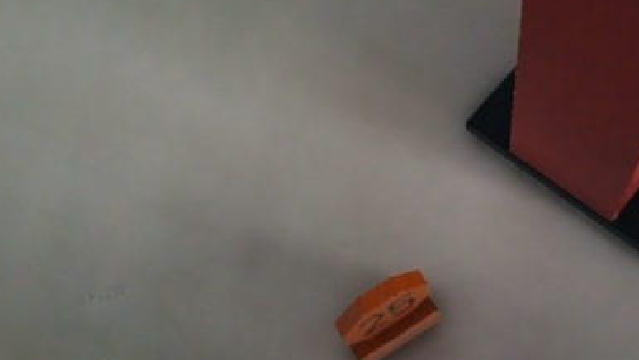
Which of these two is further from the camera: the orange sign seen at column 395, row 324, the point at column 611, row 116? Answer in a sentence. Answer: Comparing the orange sign seen at column 395, row 324 with the point at column 611, row 116, the object at greater depth is the orange sign seen at column 395, row 324.
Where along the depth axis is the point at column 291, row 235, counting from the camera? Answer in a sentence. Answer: The point at column 291, row 235 is at a depth of 15.2 inches.
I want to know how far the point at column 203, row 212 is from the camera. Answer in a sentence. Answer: Seen from the camera, the point at column 203, row 212 lies at a depth of 15.7 inches.
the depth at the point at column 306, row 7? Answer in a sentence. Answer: From the viewpoint of this photo, the point at column 306, row 7 is 17.1 inches away.
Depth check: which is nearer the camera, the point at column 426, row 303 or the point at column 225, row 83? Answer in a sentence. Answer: Between the point at column 225, row 83 and the point at column 426, row 303, the nearer to the camera turns out to be the point at column 426, row 303.
